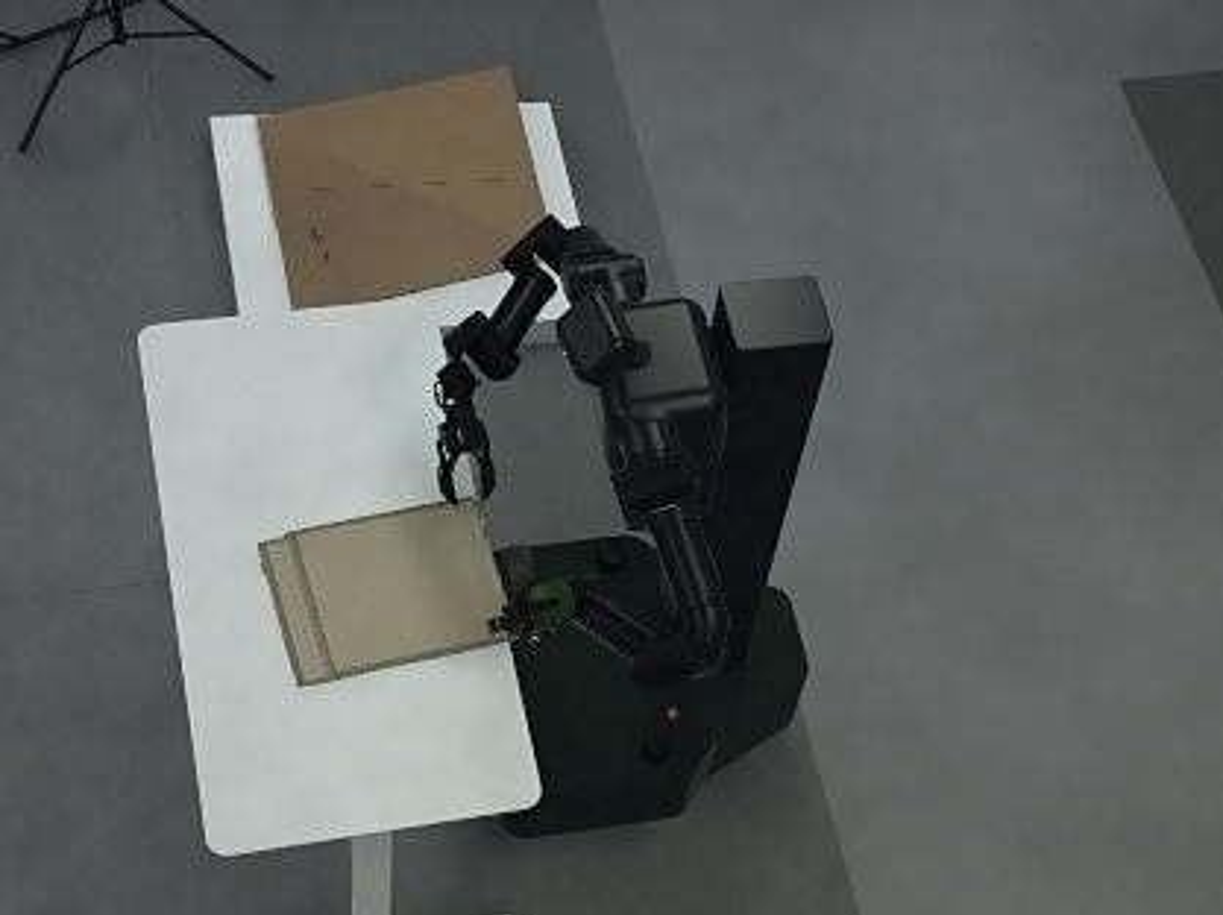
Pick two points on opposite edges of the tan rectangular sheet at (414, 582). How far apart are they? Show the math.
Physical size ~ 42.3 cm
Edges: (276, 614), (495, 565)
Apparent size = sqrt((495 - 276)**2 + (614 - 565)**2) = 224 px
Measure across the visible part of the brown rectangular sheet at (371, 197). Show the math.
Physical size ~ 67.0 cm
Edges: (275, 218), (533, 164)
Apparent size = sqrt((533 - 275)**2 + (218 - 164)**2) = 264 px
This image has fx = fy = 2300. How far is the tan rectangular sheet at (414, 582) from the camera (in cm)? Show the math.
Depth = focal length * physical size / apparent size = 2300 * 42.3 / 224 = 434.3 cm
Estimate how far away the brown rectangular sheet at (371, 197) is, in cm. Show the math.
Depth = focal length * physical size / apparent size = 2300 * 67.0 / 264 = 583.7 cm
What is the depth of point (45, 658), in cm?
508.3
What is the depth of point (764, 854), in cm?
504.9
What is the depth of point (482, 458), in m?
4.445
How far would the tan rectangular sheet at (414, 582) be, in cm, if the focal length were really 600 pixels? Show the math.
Depth = focal length * physical size / apparent size = 600 * 42.3 / 224 = 113.3 cm
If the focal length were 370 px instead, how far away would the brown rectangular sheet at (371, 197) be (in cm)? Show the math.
Depth = focal length * physical size / apparent size = 370 * 67.0 / 264 = 93.9 cm
